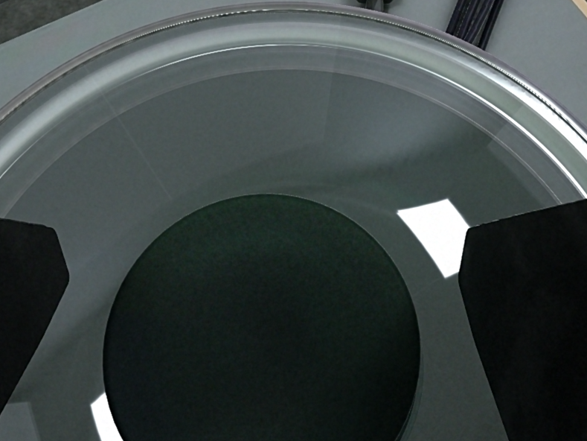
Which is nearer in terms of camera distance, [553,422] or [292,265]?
[553,422]

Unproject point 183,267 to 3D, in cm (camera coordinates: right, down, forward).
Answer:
(-1.8, 0.8, 9.9)

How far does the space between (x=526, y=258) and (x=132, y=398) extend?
60 mm

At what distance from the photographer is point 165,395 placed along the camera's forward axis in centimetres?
9.3

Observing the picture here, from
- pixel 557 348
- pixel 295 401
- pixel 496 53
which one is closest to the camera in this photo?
pixel 557 348

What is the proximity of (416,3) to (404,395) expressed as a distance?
0.32m

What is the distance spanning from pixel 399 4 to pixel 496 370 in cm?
31.7

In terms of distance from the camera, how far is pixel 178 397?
9.3 centimetres

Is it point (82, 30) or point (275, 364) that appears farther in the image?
point (82, 30)

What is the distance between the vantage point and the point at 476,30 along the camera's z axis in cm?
33.5

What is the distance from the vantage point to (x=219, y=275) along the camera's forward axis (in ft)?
0.32

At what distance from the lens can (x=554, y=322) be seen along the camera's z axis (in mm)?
66

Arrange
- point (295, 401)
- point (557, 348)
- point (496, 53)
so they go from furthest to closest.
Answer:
point (496, 53) > point (295, 401) > point (557, 348)

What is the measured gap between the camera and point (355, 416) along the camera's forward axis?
0.09 m

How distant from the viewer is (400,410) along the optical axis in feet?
0.30

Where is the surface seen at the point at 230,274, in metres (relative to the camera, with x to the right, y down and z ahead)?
(-0.010, 0.009, 0.098)

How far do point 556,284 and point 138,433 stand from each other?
2.47 inches

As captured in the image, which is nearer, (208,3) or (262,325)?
(262,325)

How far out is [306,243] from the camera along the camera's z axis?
0.10 m

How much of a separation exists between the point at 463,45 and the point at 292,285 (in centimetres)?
9.9

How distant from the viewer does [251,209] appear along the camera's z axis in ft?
0.34

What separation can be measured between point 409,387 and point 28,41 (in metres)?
0.35

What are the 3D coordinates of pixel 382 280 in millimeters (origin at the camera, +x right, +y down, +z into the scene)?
(14, 10, 98)
